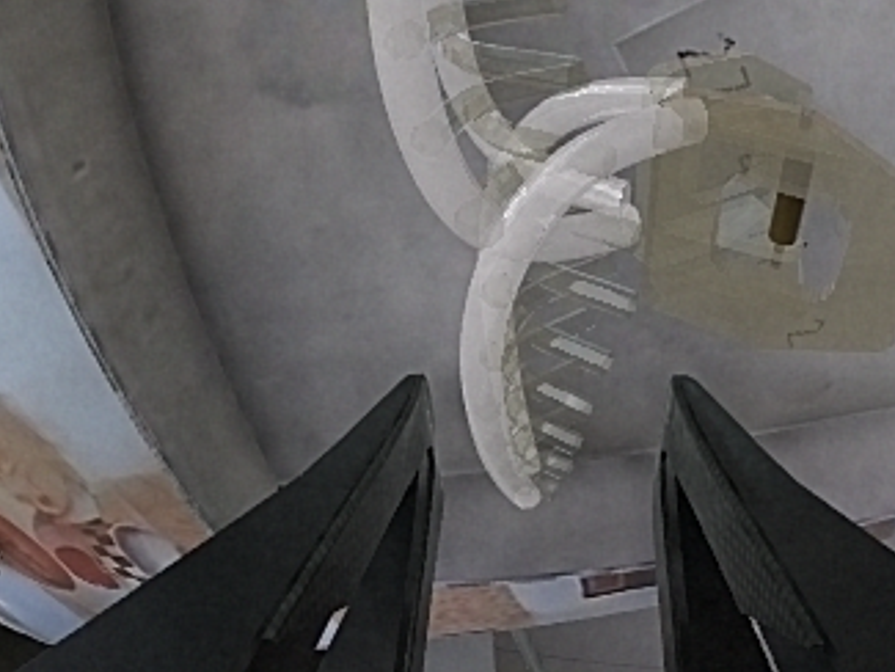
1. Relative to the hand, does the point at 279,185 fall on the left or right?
left
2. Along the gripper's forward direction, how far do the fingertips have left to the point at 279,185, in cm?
0.6
